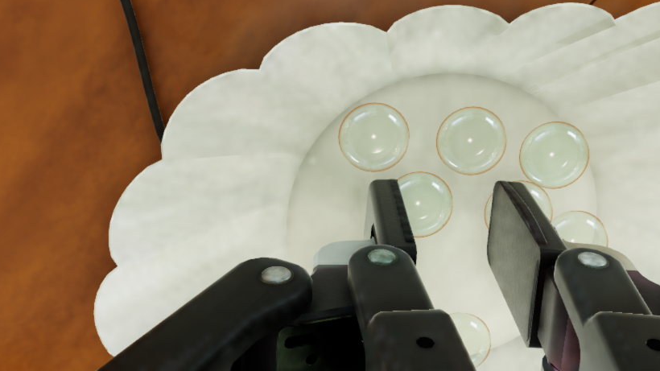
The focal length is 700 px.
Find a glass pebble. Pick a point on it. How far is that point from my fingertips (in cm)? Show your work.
Where the fingertips would meet: pixel (442, 214), depth ≈ 16.8 cm
Glass pebble: pixel (471, 140), depth ≈ 17.2 cm
Forward = object depth - fingertip depth = 17.2 - 16.8 = 0.4 cm
Right of the fingertips ≈ 0.8 cm
Down from the fingertips ≈ -1.8 cm
Distance = √(forward² + right² + down²) = √(0.4² + 0.8² + (-1.8)²) = 2.0 cm
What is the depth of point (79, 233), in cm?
18.6
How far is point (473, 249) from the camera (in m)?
0.19
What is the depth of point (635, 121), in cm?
17.1
